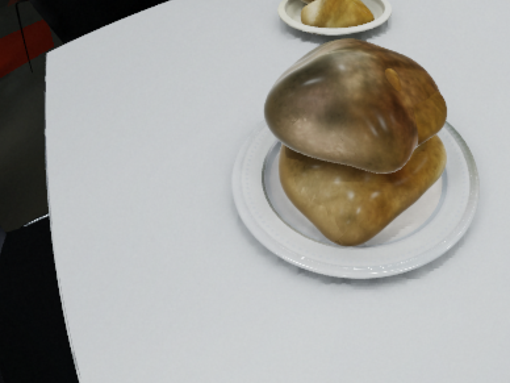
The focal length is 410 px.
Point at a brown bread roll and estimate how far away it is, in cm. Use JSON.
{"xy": [326, 91], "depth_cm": 23.7}
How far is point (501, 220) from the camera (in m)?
0.269
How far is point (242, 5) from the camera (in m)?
0.554
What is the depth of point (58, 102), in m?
0.431
